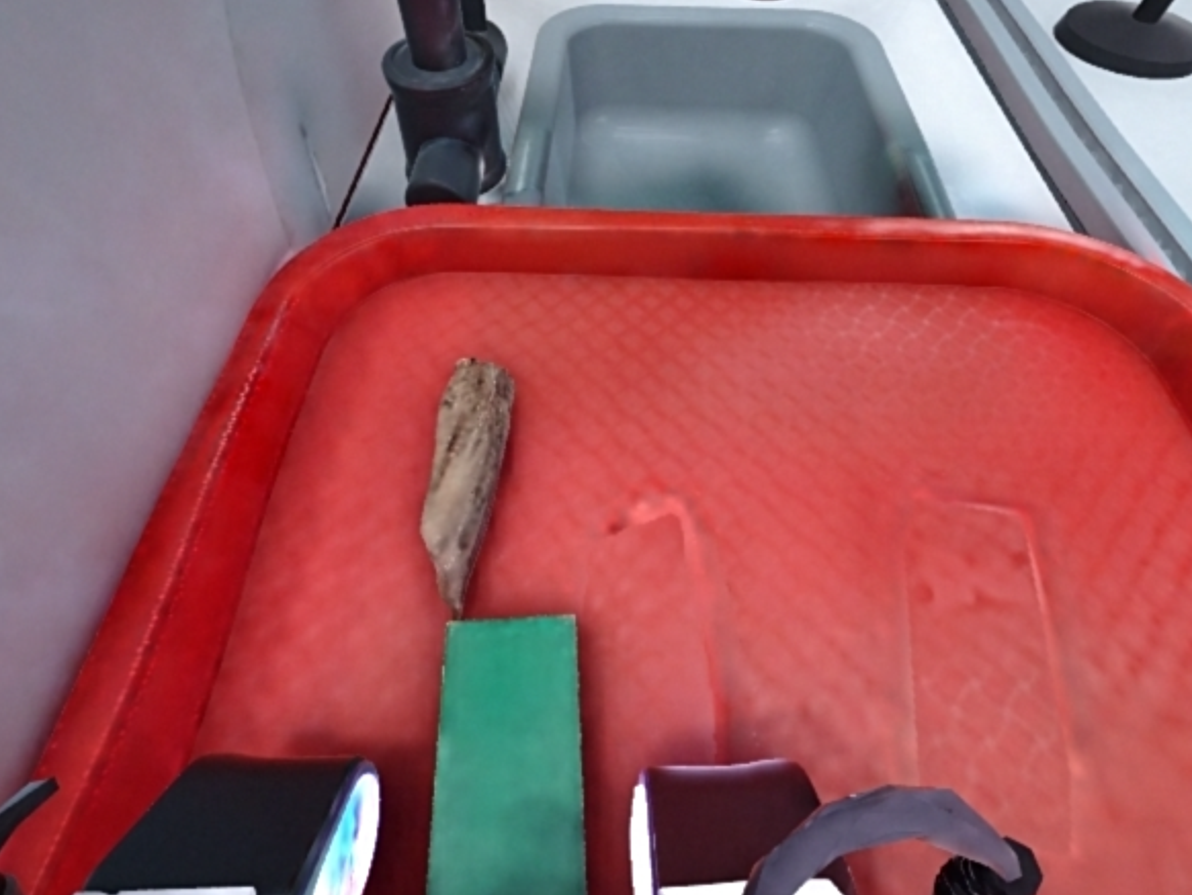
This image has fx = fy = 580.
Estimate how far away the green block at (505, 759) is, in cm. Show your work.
Actual size ≈ 2.9 cm
Edge pixels: (436, 759), (581, 759)
Size in the image = 581 - 436 = 145 px
Depth = focal length * actual size / size in the image = 580 * 2.9 / 145 = 11.6 cm
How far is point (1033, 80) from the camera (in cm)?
26.9
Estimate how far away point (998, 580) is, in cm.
14.8
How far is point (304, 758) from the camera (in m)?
0.10
